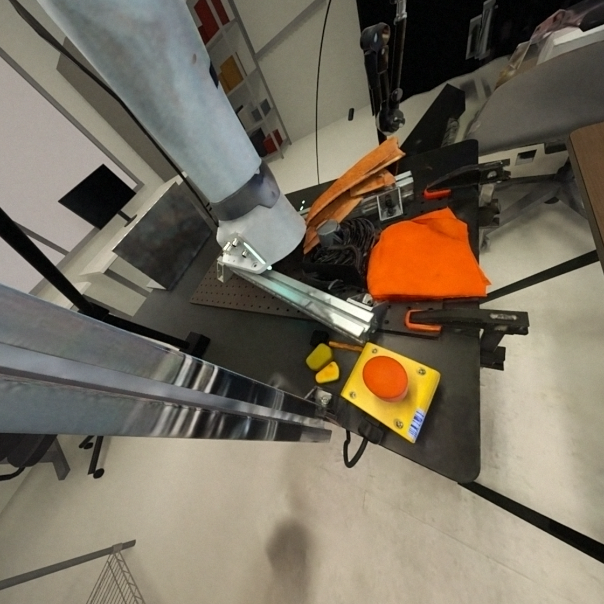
Input: How much further away from here is the orange folded cloth near (414, 262) than the clamp near (428, 320)?
[A] 2.8 centimetres [B] 5.4 centimetres [C] 1.4 centimetres
Output: B
Input: Looking at this photo, what's the depth of the light orange folded sheet near (360, 180)?
[A] 105.3 centimetres [B] 173.3 centimetres [C] 38.9 centimetres [D] 64.0 centimetres
Output: C
Input: does the yellow emergency stop box near (395, 389) sit further than 13 centimetres away from the lens
[A] Yes [B] No
Output: A
Input: camera to pixel (151, 118) distance pls
[A] 13.0 centimetres [B] 21.0 centimetres [C] 34.1 centimetres
Output: B
Input: Estimate the distance from the camera to pixel (283, 277).
[A] 39.2 centimetres [B] 20.2 centimetres
Output: A
Input: Tell me the distance between the camera and pixel (449, 338).
[A] 27.6 centimetres [B] 40.5 centimetres
Output: A
Input: Which has more distance from the camera: pixel (546, 419) or pixel (398, 294)?
[A] pixel (398, 294) [B] pixel (546, 419)
Output: B
